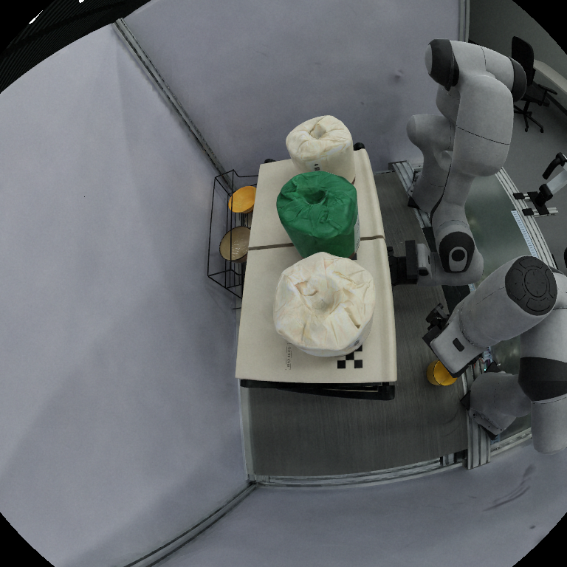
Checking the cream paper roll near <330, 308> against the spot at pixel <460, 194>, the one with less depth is the cream paper roll near <330, 308>.
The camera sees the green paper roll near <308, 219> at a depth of 0.313m.
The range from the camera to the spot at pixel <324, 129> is 0.372m.
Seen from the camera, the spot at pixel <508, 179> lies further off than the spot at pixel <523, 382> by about 0.582m.
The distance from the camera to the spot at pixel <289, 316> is 0.260m.
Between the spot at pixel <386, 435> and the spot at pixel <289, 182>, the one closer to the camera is the spot at pixel <289, 182>.
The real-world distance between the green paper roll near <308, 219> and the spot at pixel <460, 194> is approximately 0.427m.
